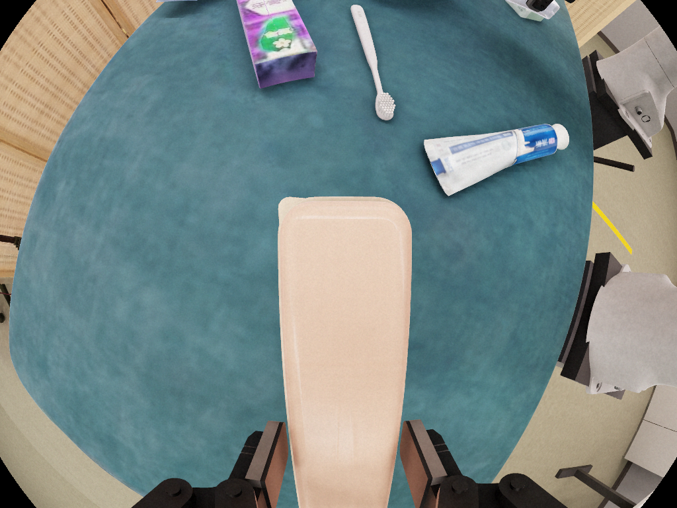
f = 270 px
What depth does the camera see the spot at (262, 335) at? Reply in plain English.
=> The depth is 212 millimeters.
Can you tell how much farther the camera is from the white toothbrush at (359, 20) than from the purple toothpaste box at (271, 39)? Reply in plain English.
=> The white toothbrush at (359, 20) sits 44 millimeters further back.
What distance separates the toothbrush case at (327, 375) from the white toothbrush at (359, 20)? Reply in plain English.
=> That's roughly 346 millimeters.
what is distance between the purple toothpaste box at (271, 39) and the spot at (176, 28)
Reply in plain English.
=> ~182 millimeters
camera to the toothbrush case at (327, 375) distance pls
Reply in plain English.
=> Approximately 83 millimeters.
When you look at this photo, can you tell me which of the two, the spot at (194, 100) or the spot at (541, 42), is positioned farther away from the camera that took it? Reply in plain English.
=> The spot at (541, 42) is the more distant one.
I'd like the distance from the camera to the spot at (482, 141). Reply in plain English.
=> Its depth is about 218 millimeters.
